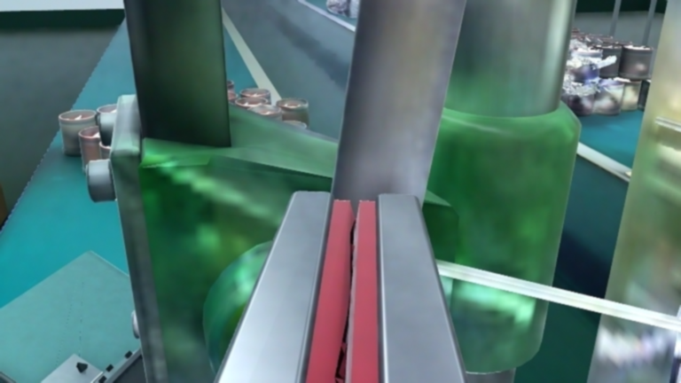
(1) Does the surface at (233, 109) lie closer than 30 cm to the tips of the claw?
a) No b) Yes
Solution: b) Yes
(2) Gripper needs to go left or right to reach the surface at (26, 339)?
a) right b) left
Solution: b) left
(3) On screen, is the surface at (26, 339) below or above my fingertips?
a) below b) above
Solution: a) below
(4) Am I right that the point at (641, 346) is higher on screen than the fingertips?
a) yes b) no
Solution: b) no
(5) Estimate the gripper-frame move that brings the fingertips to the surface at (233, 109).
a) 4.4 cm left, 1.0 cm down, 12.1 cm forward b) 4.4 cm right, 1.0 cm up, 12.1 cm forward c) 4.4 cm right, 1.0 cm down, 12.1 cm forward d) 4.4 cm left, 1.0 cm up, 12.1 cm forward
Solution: a) 4.4 cm left, 1.0 cm down, 12.1 cm forward
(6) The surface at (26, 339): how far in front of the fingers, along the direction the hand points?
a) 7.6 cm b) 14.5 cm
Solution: b) 14.5 cm
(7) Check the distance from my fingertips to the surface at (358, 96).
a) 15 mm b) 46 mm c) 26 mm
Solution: c) 26 mm
